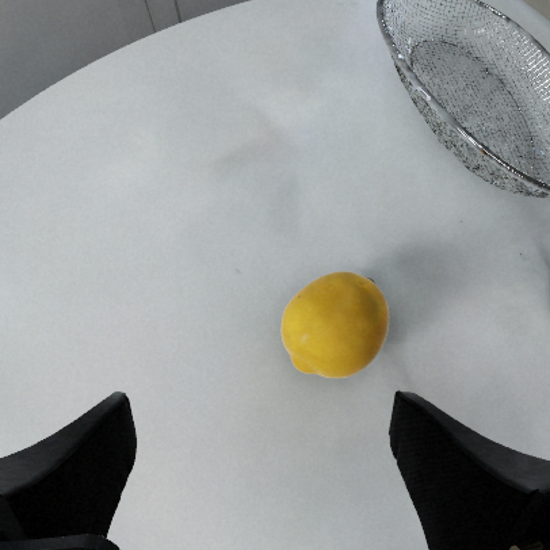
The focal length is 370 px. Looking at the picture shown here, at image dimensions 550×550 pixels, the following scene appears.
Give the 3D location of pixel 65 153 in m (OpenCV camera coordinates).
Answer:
(-0.198, -0.122, 0.303)

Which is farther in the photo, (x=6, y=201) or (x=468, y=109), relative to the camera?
(x=468, y=109)

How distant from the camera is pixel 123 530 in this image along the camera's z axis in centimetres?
18.8

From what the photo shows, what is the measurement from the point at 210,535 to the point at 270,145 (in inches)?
11.61

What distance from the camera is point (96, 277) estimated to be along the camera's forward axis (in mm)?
255

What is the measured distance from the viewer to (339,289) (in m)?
0.193

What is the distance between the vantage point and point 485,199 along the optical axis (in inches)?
11.02

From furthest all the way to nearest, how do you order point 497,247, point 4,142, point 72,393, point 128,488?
1. point 4,142
2. point 497,247
3. point 72,393
4. point 128,488

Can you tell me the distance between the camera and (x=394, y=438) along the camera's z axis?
4.46 inches

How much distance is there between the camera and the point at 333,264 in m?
0.256

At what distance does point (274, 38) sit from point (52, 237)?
0.312 meters

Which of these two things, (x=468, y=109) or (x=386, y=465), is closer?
(x=386, y=465)

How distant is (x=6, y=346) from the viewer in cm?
23.4

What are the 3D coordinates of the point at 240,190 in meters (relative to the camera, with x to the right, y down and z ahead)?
(-0.026, -0.066, 0.280)

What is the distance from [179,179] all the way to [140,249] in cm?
6.7

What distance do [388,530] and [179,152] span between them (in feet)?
1.073

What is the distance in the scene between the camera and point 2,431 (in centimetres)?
20.9
